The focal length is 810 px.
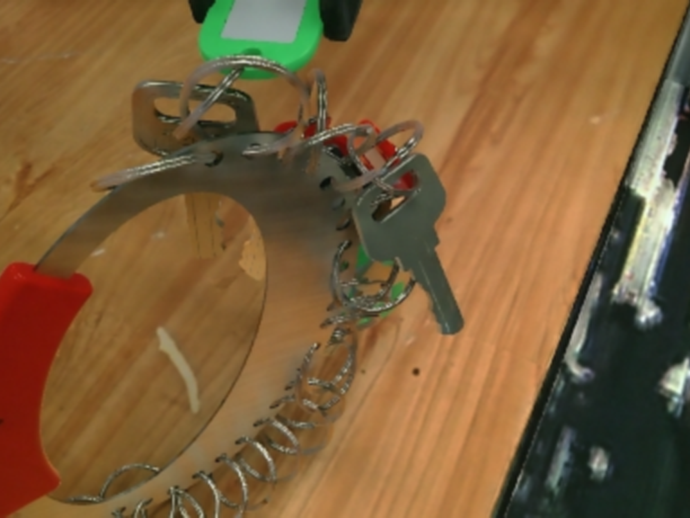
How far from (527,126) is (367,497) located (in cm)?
17.4

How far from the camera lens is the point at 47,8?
36.7cm

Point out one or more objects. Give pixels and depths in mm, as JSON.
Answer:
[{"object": "keyring", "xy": [0, 443], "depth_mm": 173}]

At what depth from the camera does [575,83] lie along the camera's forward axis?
0.36m

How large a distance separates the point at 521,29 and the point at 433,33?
4.2cm

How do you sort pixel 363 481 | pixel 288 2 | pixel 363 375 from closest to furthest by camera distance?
1. pixel 288 2
2. pixel 363 481
3. pixel 363 375

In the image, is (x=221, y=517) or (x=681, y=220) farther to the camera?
(x=681, y=220)

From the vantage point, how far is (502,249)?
0.30m

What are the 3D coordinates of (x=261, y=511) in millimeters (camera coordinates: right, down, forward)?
(-25, 76, 244)

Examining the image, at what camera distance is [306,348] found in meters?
0.22

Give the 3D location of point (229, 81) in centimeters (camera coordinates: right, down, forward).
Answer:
(-1.9, -3.0, 13.6)

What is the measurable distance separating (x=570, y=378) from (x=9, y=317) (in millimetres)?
186

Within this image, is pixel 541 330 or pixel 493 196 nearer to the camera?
pixel 541 330

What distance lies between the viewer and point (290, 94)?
0.34m

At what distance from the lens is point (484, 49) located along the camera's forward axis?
368mm

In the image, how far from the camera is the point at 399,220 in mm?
182

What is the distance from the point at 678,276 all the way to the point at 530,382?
7.5 cm

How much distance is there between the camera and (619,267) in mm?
299
